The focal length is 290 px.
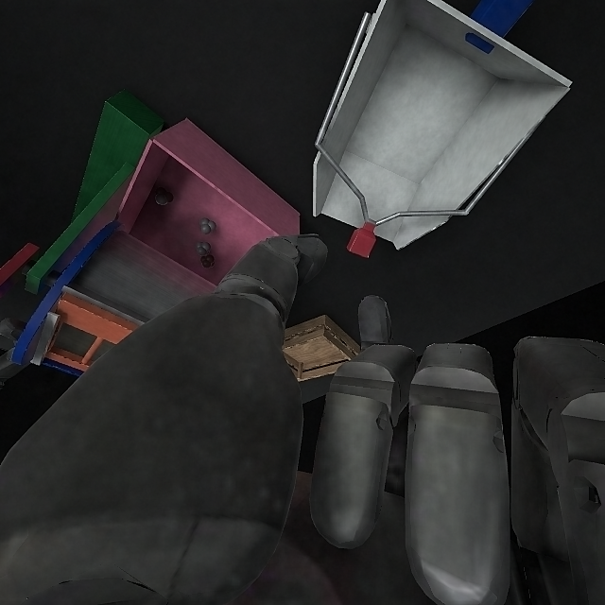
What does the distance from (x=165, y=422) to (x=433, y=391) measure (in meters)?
0.046

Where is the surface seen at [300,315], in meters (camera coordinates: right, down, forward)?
(-0.003, 0.017, 0.393)

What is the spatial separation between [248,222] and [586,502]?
10.94 inches

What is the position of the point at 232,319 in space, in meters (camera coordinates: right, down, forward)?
(-0.015, 0.004, 0.063)

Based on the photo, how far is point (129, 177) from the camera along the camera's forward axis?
0.226 metres

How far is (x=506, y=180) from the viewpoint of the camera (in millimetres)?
228

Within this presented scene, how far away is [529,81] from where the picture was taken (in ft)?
0.544

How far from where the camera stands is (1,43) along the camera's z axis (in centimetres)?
19.9

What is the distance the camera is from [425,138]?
20.9cm

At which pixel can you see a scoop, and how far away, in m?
(419, 103), 0.194 m

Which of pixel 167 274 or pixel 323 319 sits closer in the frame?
pixel 167 274

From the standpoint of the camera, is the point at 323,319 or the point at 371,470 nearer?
the point at 371,470

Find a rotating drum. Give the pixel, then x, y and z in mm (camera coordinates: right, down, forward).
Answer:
(89, 250), at (-118, -29, 162)

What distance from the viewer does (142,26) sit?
18.4 cm

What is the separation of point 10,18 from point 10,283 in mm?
171

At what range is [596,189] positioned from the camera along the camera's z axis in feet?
0.740

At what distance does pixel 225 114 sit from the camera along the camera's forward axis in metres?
0.216

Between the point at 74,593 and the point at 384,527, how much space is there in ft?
0.192

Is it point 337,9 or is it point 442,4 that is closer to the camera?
point 442,4
